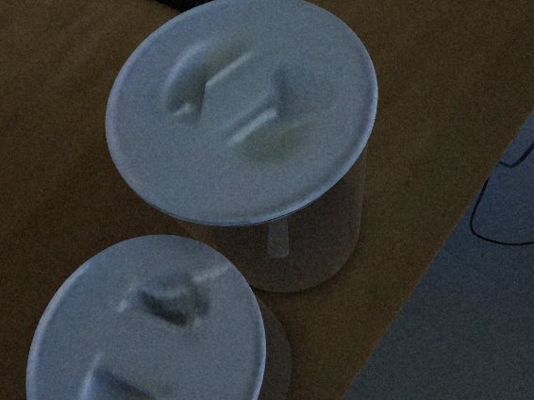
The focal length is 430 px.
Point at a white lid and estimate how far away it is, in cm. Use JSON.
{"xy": [245, 122], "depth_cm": 18.5}
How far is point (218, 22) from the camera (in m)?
0.211
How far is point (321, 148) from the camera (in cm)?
17.4
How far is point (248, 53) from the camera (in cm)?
20.0
